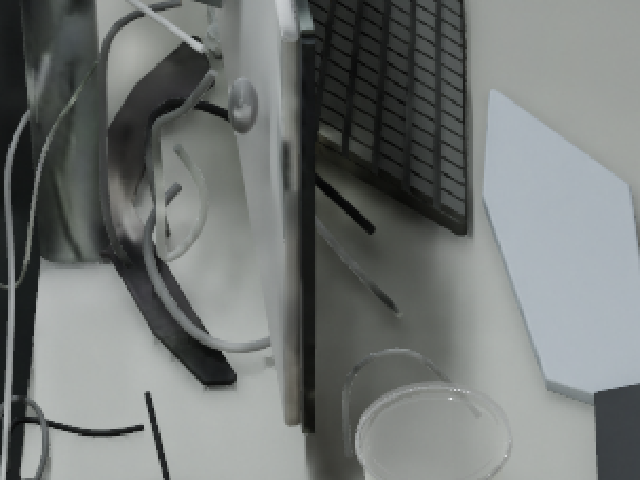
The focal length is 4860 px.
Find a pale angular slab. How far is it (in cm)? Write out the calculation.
Position in the image: (531, 201)
Edges: (503, 260), (635, 216)
Size in pixels = √((635 - 503)² + (260 - 216)²) = 139 px
Real size ≈ 11.2 cm
Depth = focal length · real size / size in pixels = 4860 · 11.2 / 139 = 391.6 cm
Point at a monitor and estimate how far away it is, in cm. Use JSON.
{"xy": [258, 62], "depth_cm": 343.7}
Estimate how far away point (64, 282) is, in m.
3.75
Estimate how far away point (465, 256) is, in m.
3.75
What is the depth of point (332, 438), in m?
3.62
